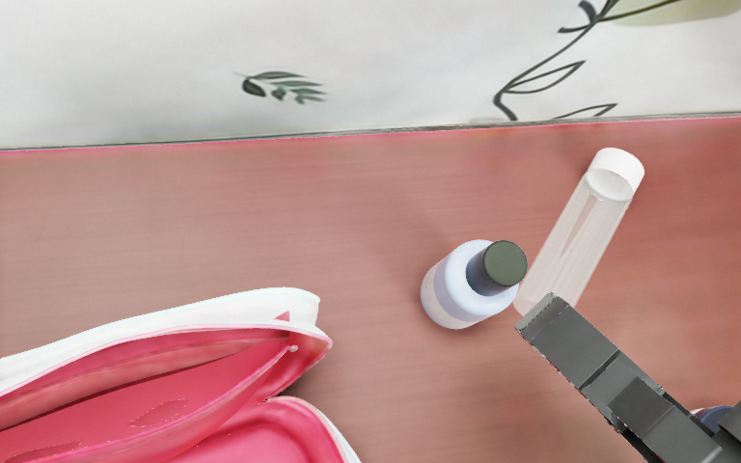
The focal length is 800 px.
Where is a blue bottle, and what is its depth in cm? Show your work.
Position in the image: (449, 302)
Endpoints: (446, 256), (485, 318)
Span in pixels = sqrt((485 - 446)^2 + (318 - 256)^2) = 73 px
Actual span: about 4.3 cm
Depth = focal length * actual span / span in pixels = 800 * 4.3 / 73 = 47.1 cm
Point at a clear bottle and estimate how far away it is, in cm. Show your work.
Position in the image: (605, 191)
Endpoints: (549, 233), (598, 261)
Span in pixels = sqrt((598 - 549)^2 + (261 - 233)^2) = 56 px
Actual span: about 3.6 cm
Depth = focal length * actual span / span in pixels = 800 * 3.6 / 56 = 51.4 cm
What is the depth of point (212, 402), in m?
0.364
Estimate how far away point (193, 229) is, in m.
0.496
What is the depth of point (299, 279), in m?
0.502
